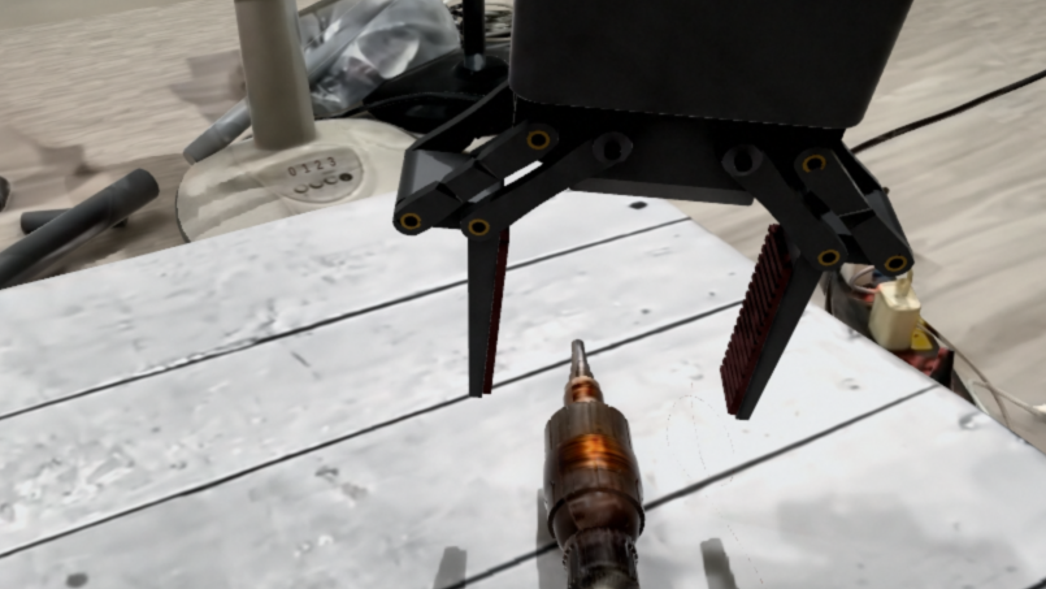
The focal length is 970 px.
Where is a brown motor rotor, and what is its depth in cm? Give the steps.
Pixel: (594, 522)
Endpoints: (543, 495), (641, 482)
Size in pixels = √((641 − 543)² + (495 − 482)²) = 99 px
True size ≈ 3.5 cm
Depth = focal length × true size ÷ size in pixels = 970 × 3.5 ÷ 99 = 34.3 cm
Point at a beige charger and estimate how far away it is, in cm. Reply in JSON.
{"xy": [895, 294], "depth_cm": 83.6}
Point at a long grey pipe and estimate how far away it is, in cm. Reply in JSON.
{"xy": [140, 191], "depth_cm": 112.3}
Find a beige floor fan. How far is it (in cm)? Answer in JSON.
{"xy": [263, 191], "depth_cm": 113.4}
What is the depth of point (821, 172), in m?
0.26
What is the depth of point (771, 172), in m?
0.26
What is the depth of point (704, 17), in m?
0.23
